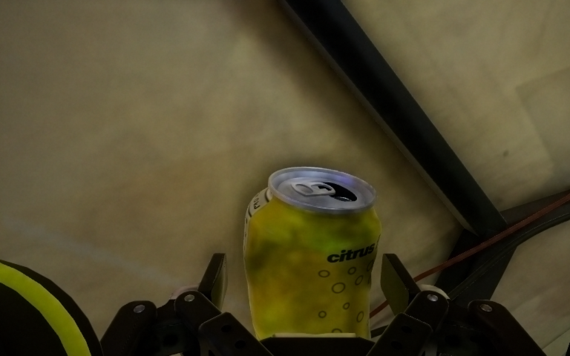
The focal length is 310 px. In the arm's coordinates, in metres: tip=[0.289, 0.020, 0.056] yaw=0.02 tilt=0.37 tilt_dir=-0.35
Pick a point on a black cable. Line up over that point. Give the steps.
Black cable: pixel (551, 224)
Spot straight below the gripper: (291, 238)
Offset right in the image ≈ 0.192 m
Offset up in the image ≈ -0.005 m (measured in the arm's xy plane; from this camera angle, the point appears above the landing spot)
Image right, in the arm's axes = (cos(yaw), sin(yaw)) = (cos(0.02), sin(0.02)) = (1.000, 0.020)
Image up, in the arm's axes = (-sin(yaw), cos(yaw)) = (-0.020, 1.000)
Move = offset right × image right + offset up × image up = 0.192 × (1.000, 0.020) + (-0.005) × (-0.020, 1.000) = (0.192, -0.001) m
New position = tip + move = (0.289, 0.020) + (0.192, -0.001) = (0.481, 0.019) m
Length of the move = √(0.192² + (-0.001)²) = 0.192 m
Lined up already (within 0.02 m)? 0.192 ≥ 0.02, so no
